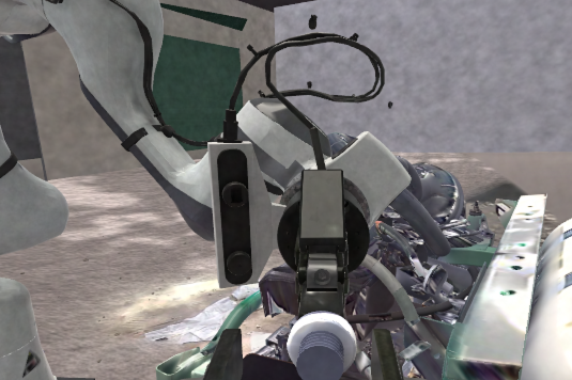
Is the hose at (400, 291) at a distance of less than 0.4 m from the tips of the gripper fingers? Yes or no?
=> yes
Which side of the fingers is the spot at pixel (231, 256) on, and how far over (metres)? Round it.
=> left: 0.07
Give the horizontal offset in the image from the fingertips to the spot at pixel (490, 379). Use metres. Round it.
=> right: 0.16
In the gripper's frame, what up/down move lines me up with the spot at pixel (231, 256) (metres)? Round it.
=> down: 0.03
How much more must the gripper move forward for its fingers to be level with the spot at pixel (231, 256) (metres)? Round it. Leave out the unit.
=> 0.17
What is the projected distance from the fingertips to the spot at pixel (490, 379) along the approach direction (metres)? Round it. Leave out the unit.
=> 0.15
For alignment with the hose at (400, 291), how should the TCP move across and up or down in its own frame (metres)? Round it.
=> right: 0.09, down: 0.10
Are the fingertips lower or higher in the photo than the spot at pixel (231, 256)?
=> lower
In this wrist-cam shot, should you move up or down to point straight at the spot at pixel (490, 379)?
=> down
